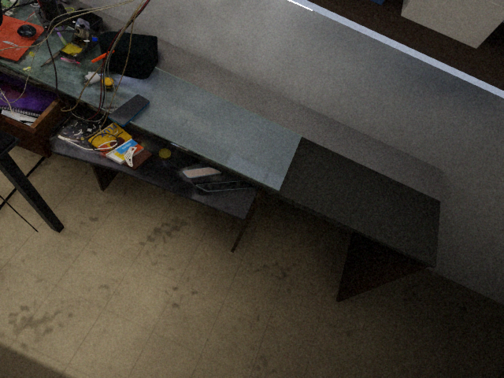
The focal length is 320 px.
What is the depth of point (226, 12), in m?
1.240
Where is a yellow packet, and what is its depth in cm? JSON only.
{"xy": [109, 130], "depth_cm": 125.0}
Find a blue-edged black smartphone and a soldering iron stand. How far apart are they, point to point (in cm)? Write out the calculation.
Blue-edged black smartphone: at (137, 104), depth ≈ 122.0 cm
Soldering iron stand: at (81, 42), depth ≈ 128.7 cm
Gap across the image ≈ 36.8 cm
Depth gap = 128.7 − 122.0 = 6.7 cm
Straight-line distance = √(gap across the image² + depth gap²) = √(36.8² + 6.7²) = 37.4 cm
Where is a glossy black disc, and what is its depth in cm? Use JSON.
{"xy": [22, 31], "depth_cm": 124.0}
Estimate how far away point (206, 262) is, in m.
1.819
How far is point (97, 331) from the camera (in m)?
1.532
